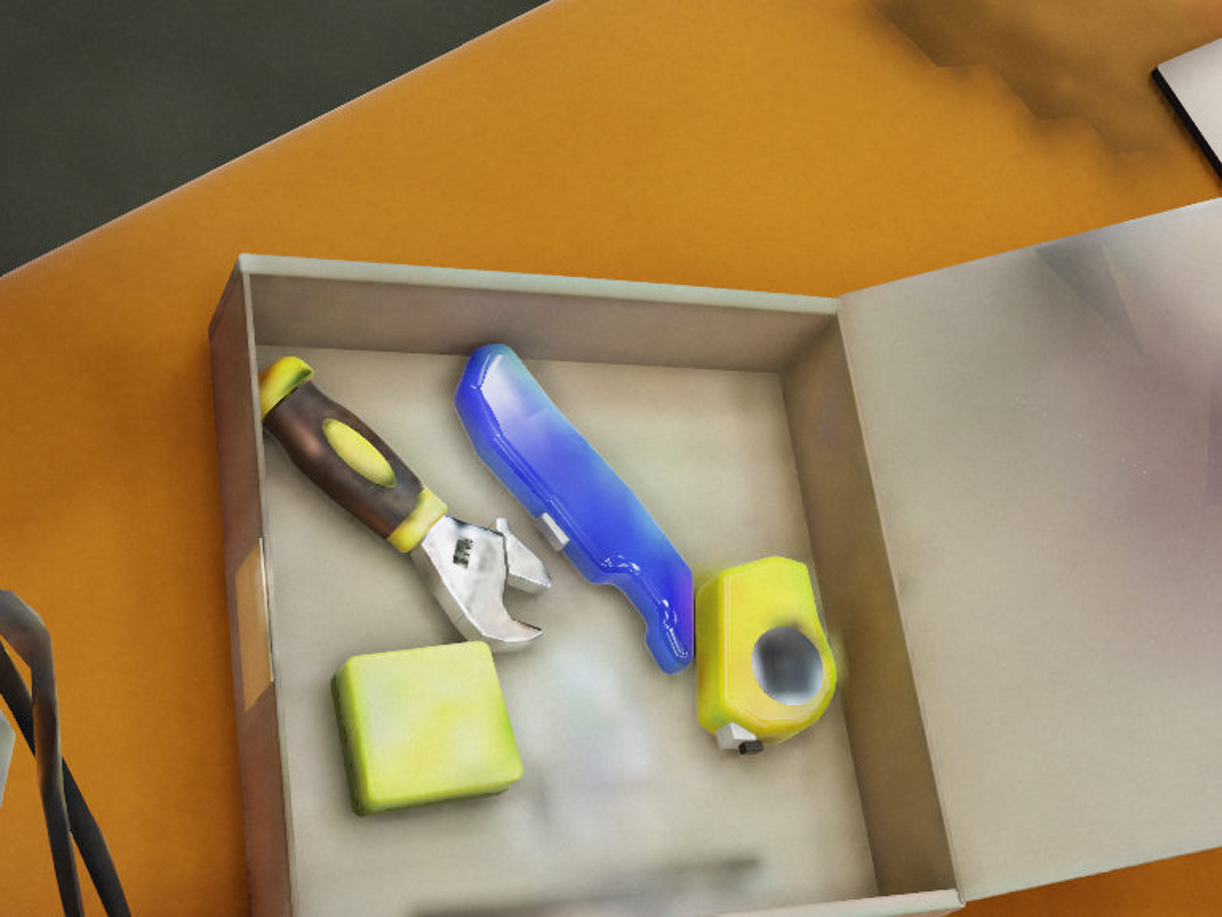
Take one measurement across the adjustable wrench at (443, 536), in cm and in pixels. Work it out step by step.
Real size ≈ 13.6 cm
Edge pixels: (272, 363), (542, 635)
Apparent size = sqrt((542 - 272)^2 + (635 - 363)^2) = 383 px
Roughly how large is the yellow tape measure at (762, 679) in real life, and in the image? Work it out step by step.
Real size ≈ 6.8 cm
Edge pixels: (730, 568), (780, 741)
Apparent size = sqrt((780 - 730)^2 + (741 - 568)^2) = 180 px
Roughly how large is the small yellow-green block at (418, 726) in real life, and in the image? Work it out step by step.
Real size ≈ 5.6 cm
Edge pixels: (340, 740), (507, 712)
Apparent size = sqrt((507 - 340)^2 + (740 - 712)^2) = 169 px
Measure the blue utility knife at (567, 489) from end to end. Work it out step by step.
Real size ≈ 13.2 cm
Edge pixels: (464, 368), (693, 637)
Apparent size = sqrt((693 - 464)^2 + (637 - 368)^2) = 353 px
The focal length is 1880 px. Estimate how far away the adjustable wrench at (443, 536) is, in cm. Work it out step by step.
Depth = focal length * real size / apparent size = 1880 * 13.6 / 383 = 66.8 cm
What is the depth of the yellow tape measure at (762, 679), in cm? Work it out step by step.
Depth = focal length * real size / apparent size = 1880 * 6.8 / 180 = 71.0 cm
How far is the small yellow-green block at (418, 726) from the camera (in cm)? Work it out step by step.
Depth = focal length * real size / apparent size = 1880 * 5.6 / 169 = 62.3 cm
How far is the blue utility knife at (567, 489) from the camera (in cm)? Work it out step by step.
Depth = focal length * real size / apparent size = 1880 * 13.2 / 353 = 70.3 cm
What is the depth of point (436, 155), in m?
0.792
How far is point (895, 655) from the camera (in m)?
0.713
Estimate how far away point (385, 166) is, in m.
0.781
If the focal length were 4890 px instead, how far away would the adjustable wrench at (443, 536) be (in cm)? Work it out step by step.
Depth = focal length * real size / apparent size = 4890 * 13.6 / 383 = 173.6 cm
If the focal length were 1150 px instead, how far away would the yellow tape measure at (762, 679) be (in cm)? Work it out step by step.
Depth = focal length * real size / apparent size = 1150 * 6.8 / 180 = 43.4 cm
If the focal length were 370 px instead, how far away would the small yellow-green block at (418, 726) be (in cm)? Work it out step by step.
Depth = focal length * real size / apparent size = 370 * 5.6 / 169 = 12.3 cm
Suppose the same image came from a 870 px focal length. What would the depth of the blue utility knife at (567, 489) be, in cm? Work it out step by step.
Depth = focal length * real size / apparent size = 870 * 13.2 / 353 = 32.5 cm
